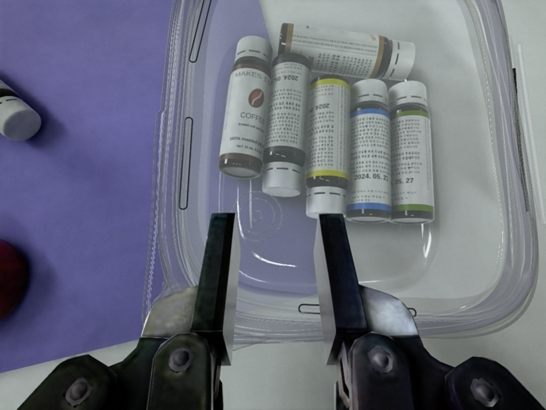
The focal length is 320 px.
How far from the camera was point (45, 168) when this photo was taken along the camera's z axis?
0.192m

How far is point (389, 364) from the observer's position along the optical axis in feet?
0.211

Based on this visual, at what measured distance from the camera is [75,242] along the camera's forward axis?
0.184 metres

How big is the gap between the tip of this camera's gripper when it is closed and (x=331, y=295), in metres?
0.033

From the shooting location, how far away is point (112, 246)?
0.602ft

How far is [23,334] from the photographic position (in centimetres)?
17.4

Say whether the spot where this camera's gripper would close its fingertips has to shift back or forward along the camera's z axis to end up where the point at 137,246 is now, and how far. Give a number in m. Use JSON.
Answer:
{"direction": "forward", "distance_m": 0.078}

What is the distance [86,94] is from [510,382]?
9.36 inches

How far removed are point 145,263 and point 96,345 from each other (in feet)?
0.160

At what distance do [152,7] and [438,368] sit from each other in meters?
0.249

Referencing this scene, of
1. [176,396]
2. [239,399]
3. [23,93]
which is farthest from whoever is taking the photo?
[23,93]

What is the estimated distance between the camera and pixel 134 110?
0.200 m

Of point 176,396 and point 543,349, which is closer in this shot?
point 176,396

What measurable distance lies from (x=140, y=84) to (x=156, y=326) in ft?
0.573

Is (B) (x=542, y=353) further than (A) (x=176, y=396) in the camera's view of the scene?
Yes

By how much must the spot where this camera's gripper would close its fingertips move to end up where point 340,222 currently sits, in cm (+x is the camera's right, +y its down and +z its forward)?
(1.9, -0.4, -1.1)

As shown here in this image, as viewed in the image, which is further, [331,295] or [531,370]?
[531,370]

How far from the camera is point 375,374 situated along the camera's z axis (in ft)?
0.206

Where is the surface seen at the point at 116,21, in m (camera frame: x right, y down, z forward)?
(-0.103, -0.121, 0.212)

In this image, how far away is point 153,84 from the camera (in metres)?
0.203

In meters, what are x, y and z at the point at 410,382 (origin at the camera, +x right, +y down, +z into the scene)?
(0.026, 0.034, 0.062)

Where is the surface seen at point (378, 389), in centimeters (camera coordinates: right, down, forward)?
(2.0, 3.5, 6.1)

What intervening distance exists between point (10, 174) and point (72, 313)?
9.1 cm

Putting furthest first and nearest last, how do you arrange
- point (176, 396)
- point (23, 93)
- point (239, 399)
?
point (23, 93)
point (239, 399)
point (176, 396)

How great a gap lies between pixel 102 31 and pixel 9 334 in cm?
19.0

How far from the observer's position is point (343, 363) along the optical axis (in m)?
0.074

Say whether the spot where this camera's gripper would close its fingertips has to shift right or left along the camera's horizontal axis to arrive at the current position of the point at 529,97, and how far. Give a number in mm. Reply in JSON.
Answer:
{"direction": "right", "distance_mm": 163}
